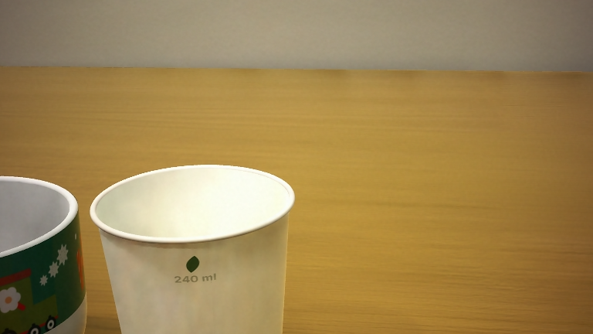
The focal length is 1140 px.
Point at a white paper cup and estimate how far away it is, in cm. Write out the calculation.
Position in the image: (216, 270)
Opposite edges: (103, 249), (287, 249)
Size in the image = 287 - 103 = 184 px
Physical size ≈ 7.7 cm
Distance = focal length × physical size / size in the image = 1140 × 7.7 / 184 = 47.7 cm
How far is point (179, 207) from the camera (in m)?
0.533
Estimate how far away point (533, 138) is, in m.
0.892
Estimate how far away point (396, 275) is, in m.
0.662
